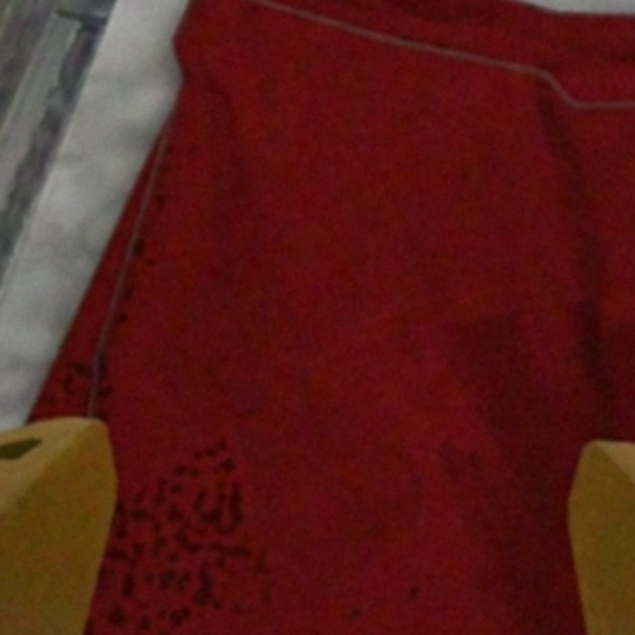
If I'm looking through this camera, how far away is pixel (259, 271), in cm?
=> 21.0 centimetres.
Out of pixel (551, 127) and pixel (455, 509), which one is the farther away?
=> Pixel (551, 127).
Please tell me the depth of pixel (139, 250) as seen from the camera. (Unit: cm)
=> 21.3 centimetres.
